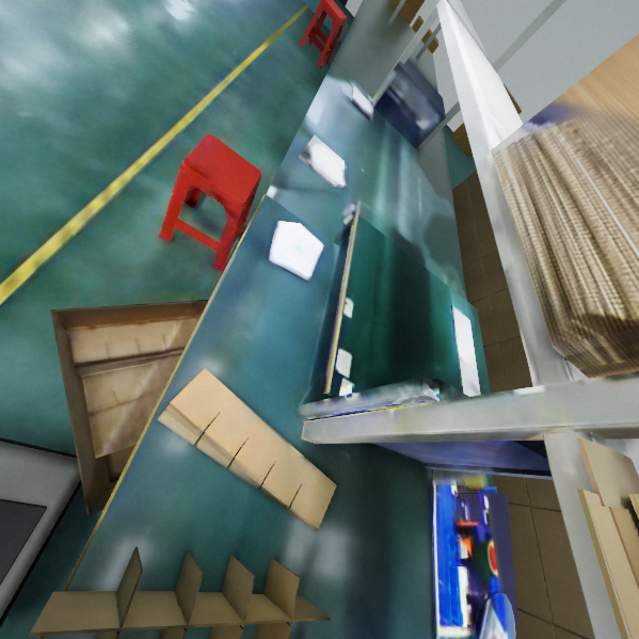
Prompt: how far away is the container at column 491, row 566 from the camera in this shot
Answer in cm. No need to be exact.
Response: 79

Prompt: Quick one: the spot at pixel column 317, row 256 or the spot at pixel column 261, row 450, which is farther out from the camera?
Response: spot at pixel column 317, row 256

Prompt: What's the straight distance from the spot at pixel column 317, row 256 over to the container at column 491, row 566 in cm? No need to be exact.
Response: 114

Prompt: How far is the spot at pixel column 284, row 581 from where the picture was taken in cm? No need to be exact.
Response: 42

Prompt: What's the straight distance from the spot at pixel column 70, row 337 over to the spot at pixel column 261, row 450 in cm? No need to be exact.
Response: 70

